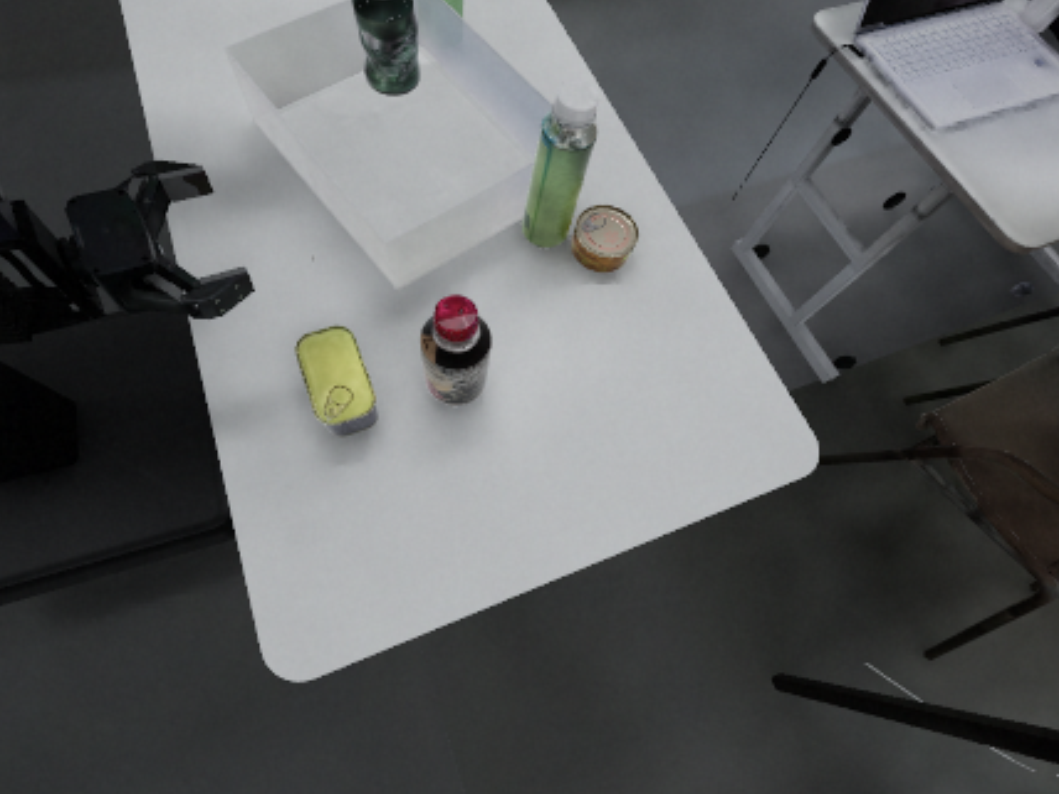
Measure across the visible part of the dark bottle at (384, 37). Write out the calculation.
Actual size ~ 6.2 cm
Opposite edges: (361, 42), (417, 32)
Size in the image = sqrt((417 - 361)**2 + (42 - 32)**2) = 57 px
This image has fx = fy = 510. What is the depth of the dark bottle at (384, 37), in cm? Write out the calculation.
Distance from the camera = focal length * actual size / size in the image = 510 * 6.2 / 57 = 55.5 cm
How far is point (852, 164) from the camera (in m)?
1.796
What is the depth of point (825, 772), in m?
1.136
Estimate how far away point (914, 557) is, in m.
1.319
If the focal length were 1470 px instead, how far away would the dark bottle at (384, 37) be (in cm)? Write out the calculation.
Distance from the camera = focal length * actual size / size in the image = 1470 * 6.2 / 57 = 159.9 cm
